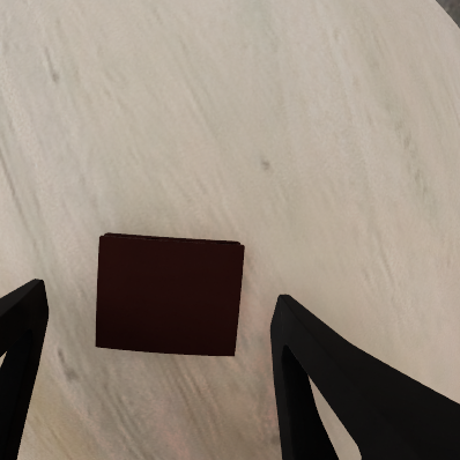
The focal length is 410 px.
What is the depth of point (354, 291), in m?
0.129
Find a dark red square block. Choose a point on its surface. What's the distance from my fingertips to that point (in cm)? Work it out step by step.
Where the fingertips would meet: at (159, 306), depth ≈ 11.1 cm
Dark red square block: at (136, 287), depth ≈ 11.9 cm
Ahead = object depth - fingertip depth = 11.9 - 11.1 = 0.8 cm
Right of the fingertips ≈ -0.7 cm
Down from the fingertips ≈ -0.3 cm
Total distance = √(ahead² + right² + down²) = √(0.8² + (-0.7)² + (-0.3)²) = 1.1 cm
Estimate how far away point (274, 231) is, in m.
0.129
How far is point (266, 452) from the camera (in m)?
0.127
